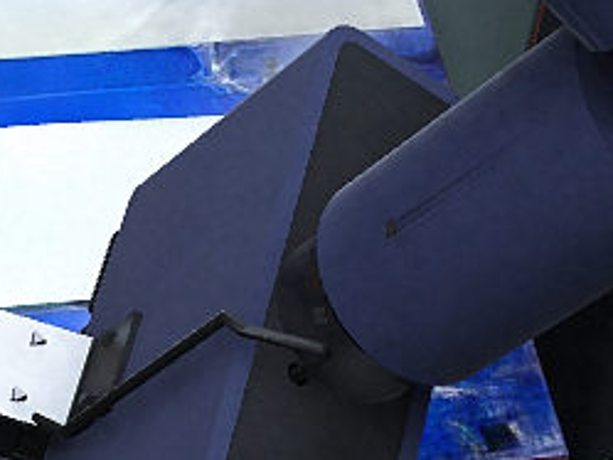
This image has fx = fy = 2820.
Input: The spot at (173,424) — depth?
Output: 58.0cm
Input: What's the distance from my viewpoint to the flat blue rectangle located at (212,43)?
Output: 87.3cm
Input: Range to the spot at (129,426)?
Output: 60.1cm
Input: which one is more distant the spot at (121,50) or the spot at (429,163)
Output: The spot at (121,50)
